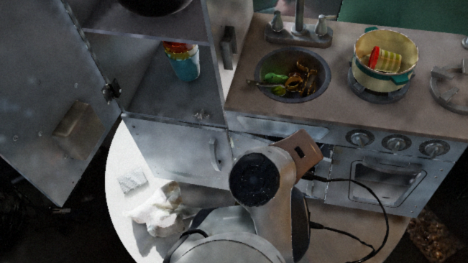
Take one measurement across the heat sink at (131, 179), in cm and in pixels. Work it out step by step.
Real span ≈ 8.0 cm
Edge pixels: (120, 186), (144, 173)
Apparent span = √((144 − 120)² + (186 − 173)²) = 27 px
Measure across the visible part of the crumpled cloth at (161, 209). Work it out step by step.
Real span ≈ 13.3 cm
Edge pixels: (152, 196), (177, 233)
Apparent span = √((177 − 152)² + (233 − 196)²) = 45 px
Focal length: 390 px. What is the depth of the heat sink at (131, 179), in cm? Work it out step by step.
Depth = focal length × real span / apparent span = 390 × 8.0 / 27 = 115.6 cm
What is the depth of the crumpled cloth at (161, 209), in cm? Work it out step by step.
Depth = focal length × real span / apparent span = 390 × 13.3 / 45 = 115.3 cm
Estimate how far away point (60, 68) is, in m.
0.693
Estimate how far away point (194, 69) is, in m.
0.923
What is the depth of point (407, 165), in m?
0.865
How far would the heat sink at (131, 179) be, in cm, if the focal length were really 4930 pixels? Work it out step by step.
Depth = focal length × real span / apparent span = 4930 × 8.0 / 27 = 1460.7 cm
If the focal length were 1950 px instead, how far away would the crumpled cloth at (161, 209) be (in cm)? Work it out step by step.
Depth = focal length × real span / apparent span = 1950 × 13.3 / 45 = 576.3 cm
